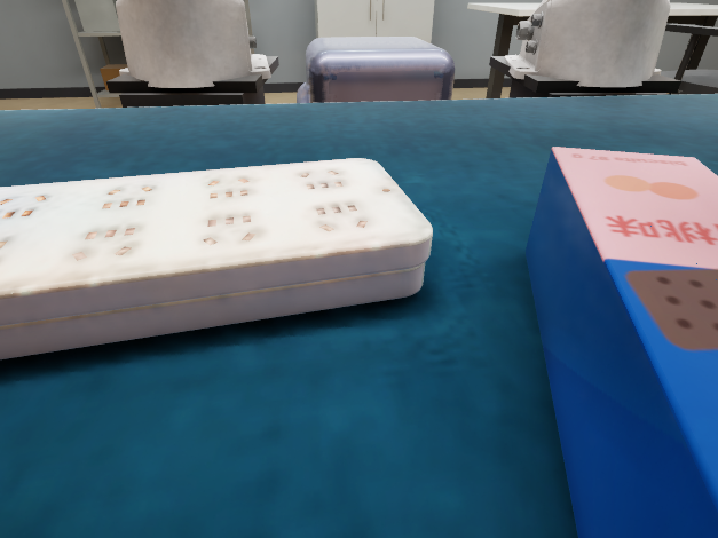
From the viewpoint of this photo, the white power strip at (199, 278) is 14 centimetres away.
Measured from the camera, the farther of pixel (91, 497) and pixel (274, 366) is pixel (274, 366).
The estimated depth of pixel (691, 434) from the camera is 6 centimetres.
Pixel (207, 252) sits 15 centimetres from the camera.
